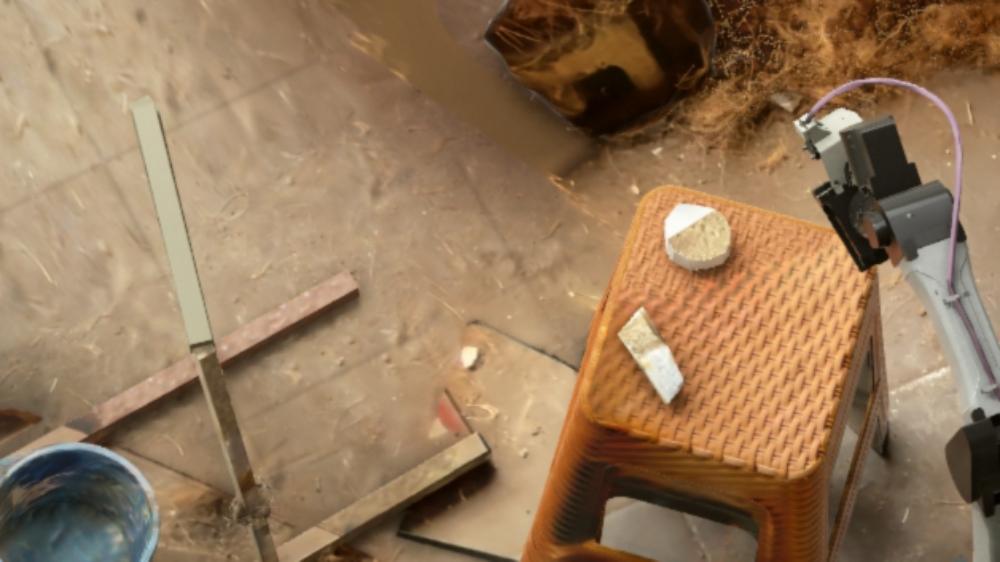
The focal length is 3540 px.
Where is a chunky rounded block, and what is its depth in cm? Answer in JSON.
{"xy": [704, 234], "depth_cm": 382.3}
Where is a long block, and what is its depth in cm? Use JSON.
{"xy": [667, 371], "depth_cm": 375.6}
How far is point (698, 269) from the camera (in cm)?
384.0
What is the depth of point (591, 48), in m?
4.482
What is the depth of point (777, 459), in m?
3.750
